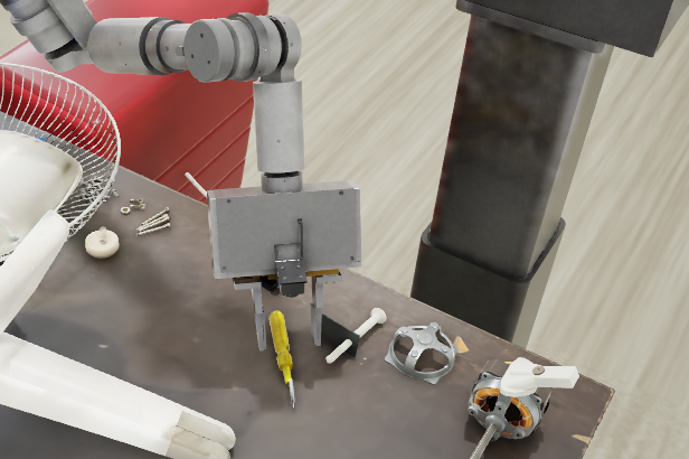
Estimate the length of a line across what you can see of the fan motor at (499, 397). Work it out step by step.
Actual size ≈ 7.5 cm
Endpoints: (477, 379), (535, 428)
Size in pixels = √((535 - 477)² + (428 - 379)²) = 76 px
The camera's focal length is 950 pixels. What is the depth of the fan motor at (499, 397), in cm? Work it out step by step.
Distance = focal length × actual size / size in pixels = 950 × 7.5 / 76 = 93.8 cm
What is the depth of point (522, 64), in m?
1.065
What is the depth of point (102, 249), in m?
1.169
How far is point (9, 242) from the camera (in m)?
1.117
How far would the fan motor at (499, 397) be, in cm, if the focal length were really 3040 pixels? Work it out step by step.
Distance = focal length × actual size / size in pixels = 3040 × 7.5 / 76 = 300.0 cm
